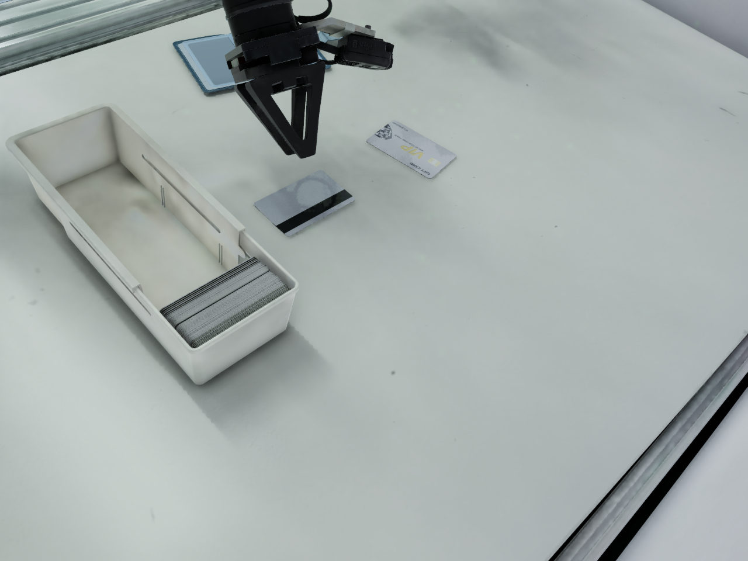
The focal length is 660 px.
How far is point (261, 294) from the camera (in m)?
0.49
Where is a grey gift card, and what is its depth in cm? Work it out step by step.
Pixel: (416, 148)
Endpoints: (378, 130), (444, 167)
Apparent size = sqrt((444 - 378)^2 + (167 - 130)^2) = 76 px
Physical size ≈ 8.5 cm
Depth = focal length * physical size / apparent size = 660 * 8.5 / 76 = 73.8 cm
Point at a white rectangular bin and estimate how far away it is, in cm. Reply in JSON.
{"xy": [117, 221], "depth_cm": 59.0}
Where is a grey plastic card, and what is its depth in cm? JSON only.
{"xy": [317, 198], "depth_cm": 64.5}
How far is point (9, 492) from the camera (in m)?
0.43
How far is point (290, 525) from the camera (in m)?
0.45
